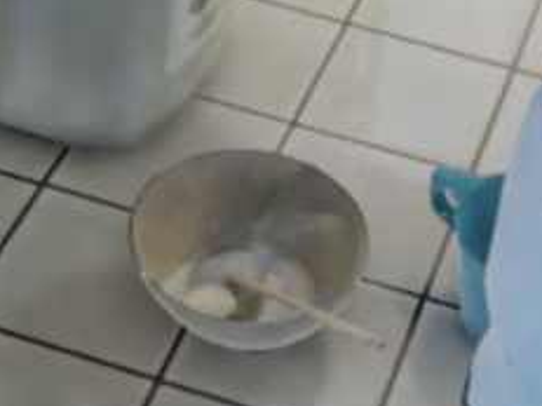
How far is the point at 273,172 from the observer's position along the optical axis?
2.990 ft

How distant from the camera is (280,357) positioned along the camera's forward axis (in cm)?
87.8

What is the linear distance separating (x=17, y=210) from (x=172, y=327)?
0.121 m

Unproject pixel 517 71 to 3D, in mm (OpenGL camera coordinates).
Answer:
(157, 84, -1085)

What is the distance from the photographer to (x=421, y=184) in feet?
3.254

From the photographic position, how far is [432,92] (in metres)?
1.058

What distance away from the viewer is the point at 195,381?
0.860m

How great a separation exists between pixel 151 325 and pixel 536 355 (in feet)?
1.387

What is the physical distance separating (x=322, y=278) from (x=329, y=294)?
0.016m

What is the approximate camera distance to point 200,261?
35.70 inches

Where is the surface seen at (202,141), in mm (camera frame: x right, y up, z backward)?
(-40, 36, -1001)

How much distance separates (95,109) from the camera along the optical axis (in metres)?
0.951

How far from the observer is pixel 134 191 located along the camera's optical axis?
96.3cm
